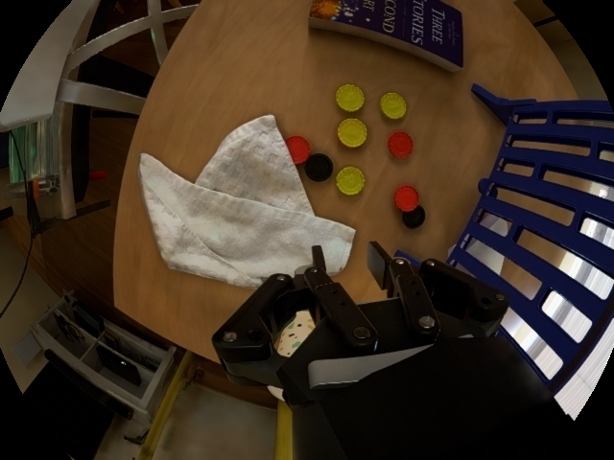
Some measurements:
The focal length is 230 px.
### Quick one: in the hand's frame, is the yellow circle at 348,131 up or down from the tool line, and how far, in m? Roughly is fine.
0.10 up

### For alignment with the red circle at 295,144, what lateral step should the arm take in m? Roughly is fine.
0.04 to the left

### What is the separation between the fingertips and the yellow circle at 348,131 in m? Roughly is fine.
0.14

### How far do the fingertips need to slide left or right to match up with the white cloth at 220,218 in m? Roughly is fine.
0.13 to the left

